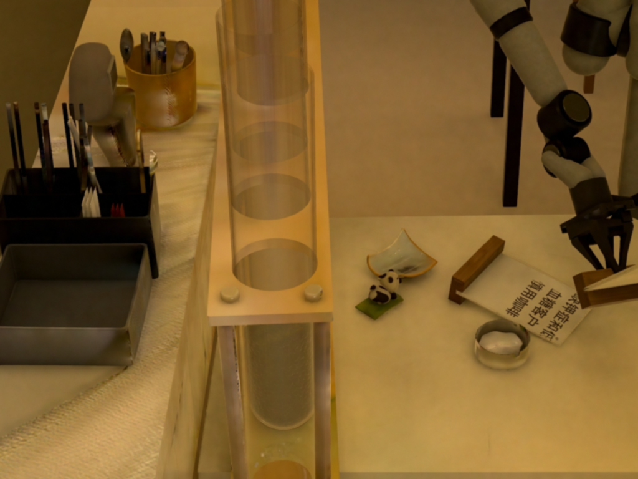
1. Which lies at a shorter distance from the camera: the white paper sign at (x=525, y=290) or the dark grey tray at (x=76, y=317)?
dark grey tray
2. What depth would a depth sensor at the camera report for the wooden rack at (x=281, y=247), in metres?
1.66
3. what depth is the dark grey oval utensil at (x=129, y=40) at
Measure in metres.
2.24
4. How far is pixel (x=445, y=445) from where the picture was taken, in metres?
2.05
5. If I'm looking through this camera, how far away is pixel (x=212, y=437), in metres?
2.08
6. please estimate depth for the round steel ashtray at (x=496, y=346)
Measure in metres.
2.20
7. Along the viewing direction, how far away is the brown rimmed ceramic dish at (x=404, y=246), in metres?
2.38
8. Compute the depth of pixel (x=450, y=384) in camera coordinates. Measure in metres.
2.15
